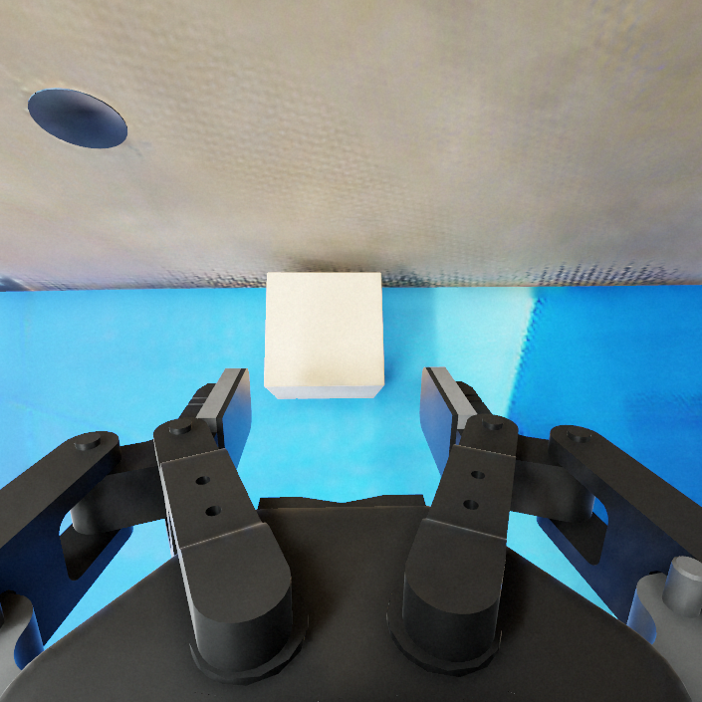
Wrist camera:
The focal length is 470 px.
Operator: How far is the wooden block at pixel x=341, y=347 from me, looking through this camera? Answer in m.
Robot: ~0.193 m
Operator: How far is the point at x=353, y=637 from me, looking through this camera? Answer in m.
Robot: ~0.061 m
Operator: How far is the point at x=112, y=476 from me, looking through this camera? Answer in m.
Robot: ~0.101 m
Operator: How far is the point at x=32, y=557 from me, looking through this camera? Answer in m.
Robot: ~0.081 m
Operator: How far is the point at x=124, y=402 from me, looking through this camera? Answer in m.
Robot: ~0.232 m
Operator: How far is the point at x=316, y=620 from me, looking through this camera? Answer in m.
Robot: ~0.063 m
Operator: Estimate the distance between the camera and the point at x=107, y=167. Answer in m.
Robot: ~0.145 m
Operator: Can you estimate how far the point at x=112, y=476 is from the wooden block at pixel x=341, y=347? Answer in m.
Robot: ~0.107 m
